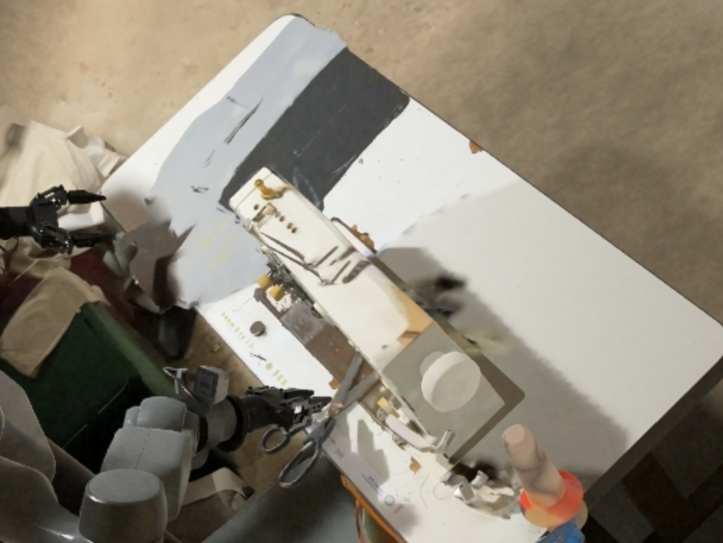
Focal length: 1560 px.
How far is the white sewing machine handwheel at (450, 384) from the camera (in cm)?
210.7
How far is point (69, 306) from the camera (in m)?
3.23
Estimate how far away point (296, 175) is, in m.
2.60
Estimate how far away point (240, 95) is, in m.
2.79
